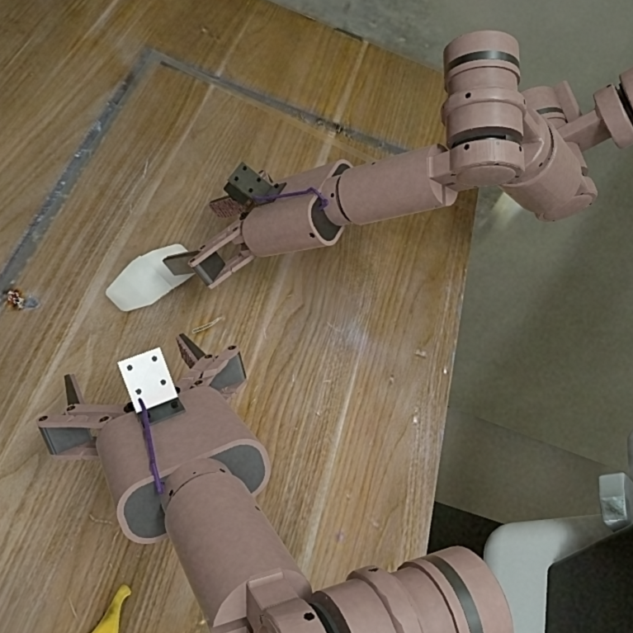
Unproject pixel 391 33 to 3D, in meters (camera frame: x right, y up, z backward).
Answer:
(0.116, 0.435, -1.082)

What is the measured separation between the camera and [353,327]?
31.26 inches

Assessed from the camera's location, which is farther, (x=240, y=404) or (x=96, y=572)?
(x=240, y=404)

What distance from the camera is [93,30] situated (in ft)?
3.110

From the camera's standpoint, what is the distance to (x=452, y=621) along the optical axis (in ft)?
0.960

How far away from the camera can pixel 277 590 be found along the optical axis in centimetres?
30.3

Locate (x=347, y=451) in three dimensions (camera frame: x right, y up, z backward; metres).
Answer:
(0.031, -0.136, -0.707)

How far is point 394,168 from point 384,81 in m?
0.572

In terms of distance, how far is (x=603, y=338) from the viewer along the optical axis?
1.483m

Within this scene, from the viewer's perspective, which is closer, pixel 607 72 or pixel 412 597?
pixel 412 597

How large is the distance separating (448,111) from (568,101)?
0.291 meters

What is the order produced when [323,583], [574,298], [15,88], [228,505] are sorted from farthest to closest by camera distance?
[574,298], [15,88], [323,583], [228,505]

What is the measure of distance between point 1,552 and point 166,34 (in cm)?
70.8

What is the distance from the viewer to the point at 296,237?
592 millimetres

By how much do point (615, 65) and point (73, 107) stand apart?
0.764 metres

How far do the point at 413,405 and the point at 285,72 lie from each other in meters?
0.530

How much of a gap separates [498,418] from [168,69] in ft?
4.064

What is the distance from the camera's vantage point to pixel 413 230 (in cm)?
90.3

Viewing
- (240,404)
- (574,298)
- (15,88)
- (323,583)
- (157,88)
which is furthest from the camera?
(574,298)

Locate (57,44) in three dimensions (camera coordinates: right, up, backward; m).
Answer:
(-0.330, 0.347, -0.914)

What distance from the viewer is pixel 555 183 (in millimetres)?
608

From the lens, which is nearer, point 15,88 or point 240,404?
point 240,404

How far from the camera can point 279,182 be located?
651 millimetres
